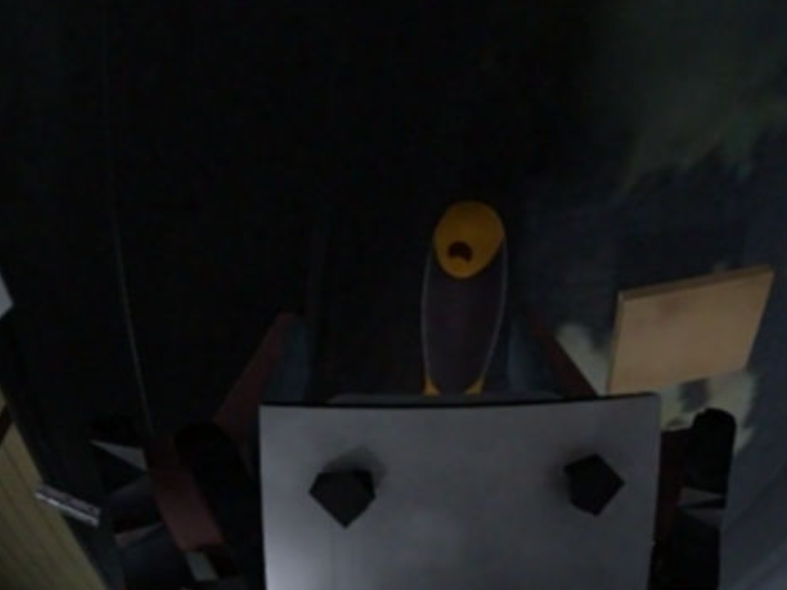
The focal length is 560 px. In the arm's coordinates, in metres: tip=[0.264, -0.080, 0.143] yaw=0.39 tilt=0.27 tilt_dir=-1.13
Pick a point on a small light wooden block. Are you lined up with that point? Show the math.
Small light wooden block: at (705, 321)
Where the gripper would land: (403, 246)
Offset right in the picture ≈ 0.137 m
Offset up in the picture ≈ -0.039 m
Picture right, in the arm's axes = (cos(yaw), sin(yaw)) = (cos(0.39), sin(0.39)) = (0.925, 0.380)
Picture up, in the arm's axes = (-sin(yaw), cos(yaw)) = (-0.380, 0.925)
Move = offset right * picture right + offset up * picture up = 0.137 * (0.925, 0.380) + (-0.039) * (-0.380, 0.925) = (0.142, 0.016) m
Goal = tip + move = (0.264, -0.080) + (0.142, 0.016) = (0.406, -0.064) m
Length of the move = sqrt(0.142^2 + 0.016^2) = 0.143 m
Lined up (within 0.02 m)? 0.143 >= 0.02, so no
